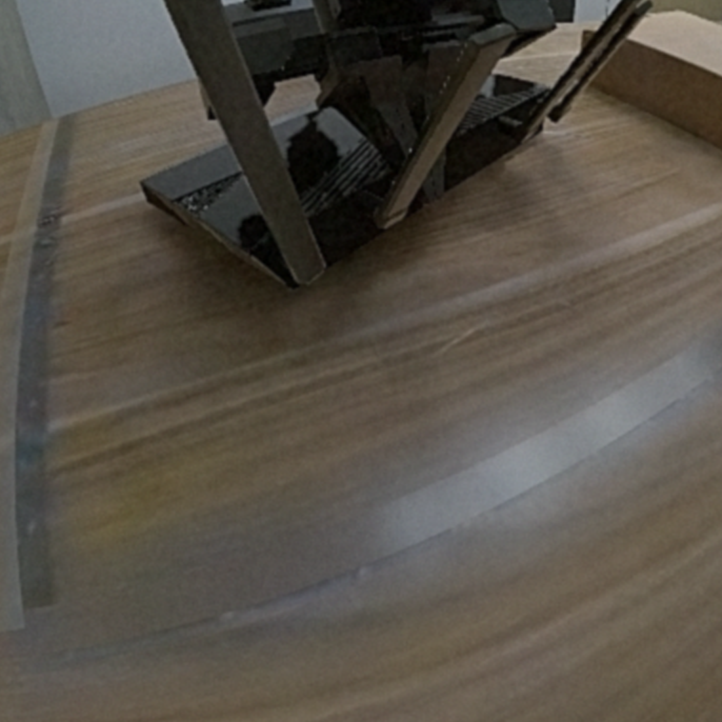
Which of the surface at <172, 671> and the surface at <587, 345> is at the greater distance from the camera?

the surface at <587, 345>

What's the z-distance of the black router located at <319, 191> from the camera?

0.250 m

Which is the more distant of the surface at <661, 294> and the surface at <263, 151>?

the surface at <661, 294>

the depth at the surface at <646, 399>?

0.204 m

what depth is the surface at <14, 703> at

0.133 m

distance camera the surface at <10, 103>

0.791 m

